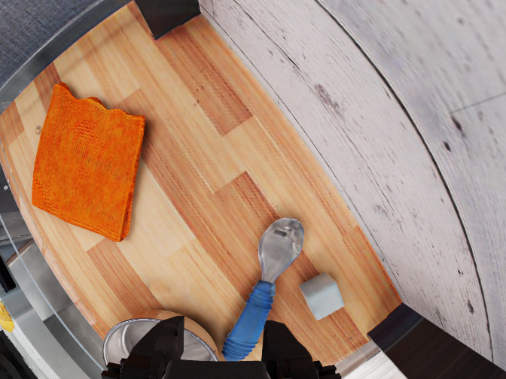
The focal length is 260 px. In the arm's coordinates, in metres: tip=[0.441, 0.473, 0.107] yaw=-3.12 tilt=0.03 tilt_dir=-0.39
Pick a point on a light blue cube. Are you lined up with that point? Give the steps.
Light blue cube: pixel (317, 299)
Spot straight below the gripper: (225, 293)
Offset right in the picture ~ 0.066 m
Offset up in the picture ~ 0.003 m
Picture right, in the arm's axes = (cos(yaw), sin(yaw)) = (cos(-3.12), sin(-3.12)) = (-1.000, -0.022)
Picture up, in the arm's axes = (-sin(yaw), cos(yaw)) = (0.022, -1.000)
Move = offset right * picture right + offset up * picture up = 0.066 * (-1.000, -0.022) + 0.003 * (0.022, -1.000) = (-0.066, -0.004) m
Goal = tip + move = (0.441, 0.473) + (-0.066, -0.004) = (0.375, 0.469) m
Distance to move = sqrt((-0.066)**2 + (-0.004)**2) = 0.066 m
Lined up (within 0.02 m)? 0.066 >= 0.02, so no
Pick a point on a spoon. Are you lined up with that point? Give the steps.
Spoon: pixel (288, 244)
Spot straight below the gripper: (225, 293)
Offset right in the picture ~ 0.048 m
Offset up in the picture ~ 0.041 m
Picture right, in the arm's axes = (cos(yaw), sin(yaw)) = (cos(-3.12), sin(-3.12)) = (-1.000, -0.022)
Picture up, in the arm's axes = (-sin(yaw), cos(yaw)) = (0.022, -1.000)
Move = offset right * picture right + offset up * picture up = 0.048 * (-1.000, -0.022) + 0.041 * (0.022, -1.000) = (-0.047, -0.042) m
Goal = tip + move = (0.441, 0.473) + (-0.047, -0.042) = (0.394, 0.431) m
Distance to move = sqrt((-0.047)**2 + (-0.042)**2) = 0.063 m
Lined up (within 0.02 m)? 0.063 >= 0.02, so no
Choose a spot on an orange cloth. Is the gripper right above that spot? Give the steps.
Orange cloth: pixel (102, 193)
Spot straight below the gripper: (225, 293)
Offset right in the picture ~ -0.097 m
Offset up in the picture ~ 0.078 m
Picture right, in the arm's axes = (cos(yaw), sin(yaw)) = (cos(-3.12), sin(-3.12)) = (-1.000, -0.022)
Picture up, in the arm's axes = (-sin(yaw), cos(yaw)) = (0.022, -1.000)
Move = offset right * picture right + offset up * picture up = -0.097 * (-1.000, -0.022) + 0.078 * (0.022, -1.000) = (0.099, -0.076) m
Goal = tip + move = (0.441, 0.473) + (0.099, -0.076) = (0.540, 0.397) m
Distance to move = sqrt(0.099**2 + (-0.076)**2) = 0.125 m
Lined up (within 0.02 m)? 0.125 >= 0.02, so no
